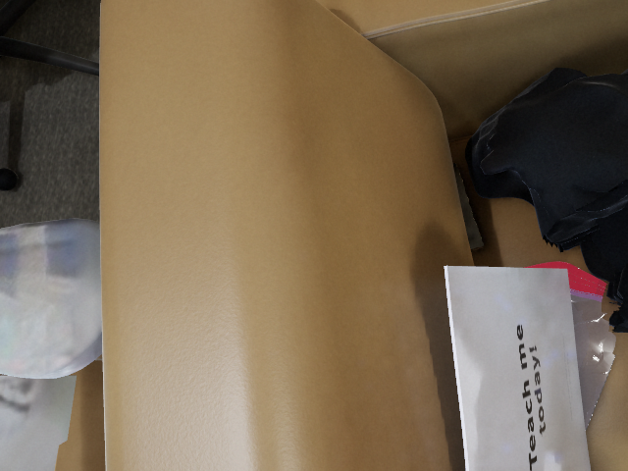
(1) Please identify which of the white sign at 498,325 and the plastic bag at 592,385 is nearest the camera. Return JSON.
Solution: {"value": "white sign"}
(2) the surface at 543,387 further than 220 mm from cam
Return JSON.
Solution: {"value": true}
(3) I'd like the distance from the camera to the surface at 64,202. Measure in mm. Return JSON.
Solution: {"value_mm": 1408}
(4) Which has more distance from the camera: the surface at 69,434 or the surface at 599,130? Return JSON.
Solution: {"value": "surface at 69,434"}
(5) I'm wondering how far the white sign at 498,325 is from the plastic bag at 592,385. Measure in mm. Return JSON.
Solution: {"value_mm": 230}
